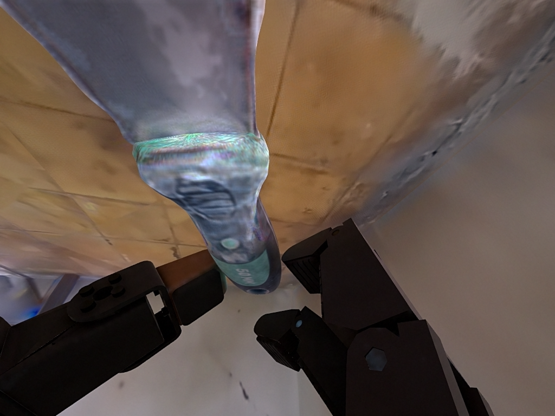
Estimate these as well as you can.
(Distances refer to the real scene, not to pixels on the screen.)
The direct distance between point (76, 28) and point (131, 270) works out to 8.0 centimetres.
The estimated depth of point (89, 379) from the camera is 6.6 centimetres.
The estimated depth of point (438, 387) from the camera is 2.6 centimetres.
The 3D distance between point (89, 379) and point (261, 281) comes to 6.8 centimetres.
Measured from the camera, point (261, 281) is 9.0 centimetres away.
